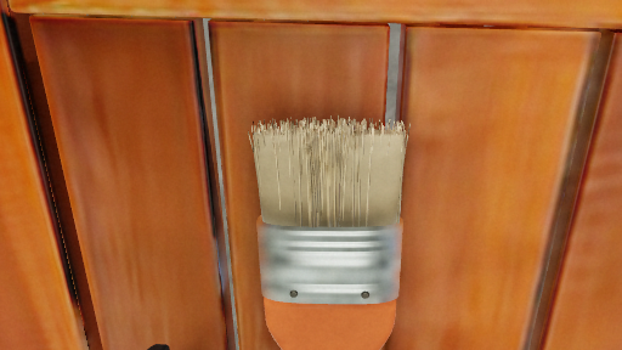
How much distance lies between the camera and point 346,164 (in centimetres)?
11.3

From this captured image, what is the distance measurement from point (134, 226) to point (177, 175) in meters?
0.020

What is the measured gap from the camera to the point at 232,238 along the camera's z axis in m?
0.135

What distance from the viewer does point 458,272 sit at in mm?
136

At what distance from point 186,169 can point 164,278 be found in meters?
0.035

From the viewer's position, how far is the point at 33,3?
112 millimetres

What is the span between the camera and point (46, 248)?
0.456 ft

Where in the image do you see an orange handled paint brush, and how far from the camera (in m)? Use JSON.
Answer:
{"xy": [314, 260], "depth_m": 0.123}

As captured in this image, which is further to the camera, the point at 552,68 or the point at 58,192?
the point at 58,192

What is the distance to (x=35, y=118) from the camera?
124 millimetres

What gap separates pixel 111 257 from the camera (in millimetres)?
140

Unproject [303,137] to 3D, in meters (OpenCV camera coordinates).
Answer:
(-0.002, -0.008, 0.112)

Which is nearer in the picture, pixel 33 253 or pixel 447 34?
pixel 447 34

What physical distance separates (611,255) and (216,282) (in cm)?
10.6

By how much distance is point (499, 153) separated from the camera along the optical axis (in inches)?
4.78

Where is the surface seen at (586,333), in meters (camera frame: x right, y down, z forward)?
(0.078, 0.045, 0.142)

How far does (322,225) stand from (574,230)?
65 millimetres
